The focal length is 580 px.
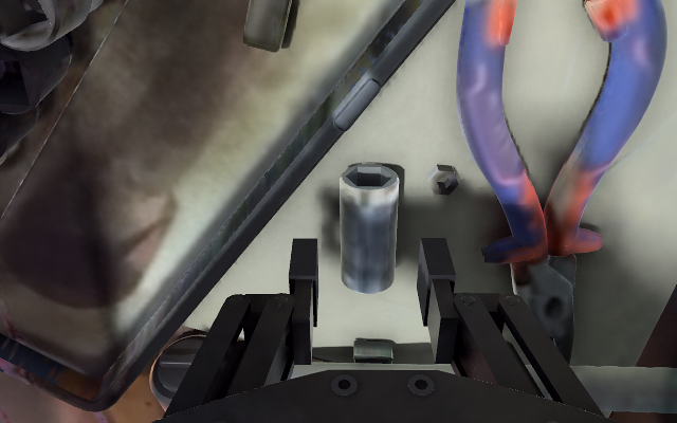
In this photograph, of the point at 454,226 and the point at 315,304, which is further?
the point at 454,226

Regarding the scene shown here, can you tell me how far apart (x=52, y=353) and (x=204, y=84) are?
137 mm

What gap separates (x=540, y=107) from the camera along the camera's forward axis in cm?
20.0

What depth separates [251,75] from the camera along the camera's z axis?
0.574ft

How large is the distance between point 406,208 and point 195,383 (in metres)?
0.12

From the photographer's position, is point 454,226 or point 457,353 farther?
point 454,226

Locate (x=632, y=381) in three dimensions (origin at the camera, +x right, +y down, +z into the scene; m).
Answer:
(0.113, 0.066, 0.223)

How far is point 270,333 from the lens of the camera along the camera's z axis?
0.13 metres

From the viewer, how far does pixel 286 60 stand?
6.79 inches

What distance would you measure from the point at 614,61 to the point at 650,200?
0.07 m

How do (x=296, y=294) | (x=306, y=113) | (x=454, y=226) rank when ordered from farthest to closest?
(x=454, y=226)
(x=306, y=113)
(x=296, y=294)

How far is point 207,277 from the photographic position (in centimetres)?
20.5

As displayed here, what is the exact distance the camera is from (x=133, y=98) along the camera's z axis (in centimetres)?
17.9

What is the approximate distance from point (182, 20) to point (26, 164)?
85 mm

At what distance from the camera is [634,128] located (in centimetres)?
18.8

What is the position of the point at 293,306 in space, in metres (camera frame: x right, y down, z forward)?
(-0.011, 0.022, 0.137)

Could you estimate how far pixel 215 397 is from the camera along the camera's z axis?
13.3 cm

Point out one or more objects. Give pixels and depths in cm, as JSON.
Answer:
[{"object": "long silver socket", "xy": [370, 270], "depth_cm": 21.0}, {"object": "small nut", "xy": [453, 180], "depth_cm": 20.9}]
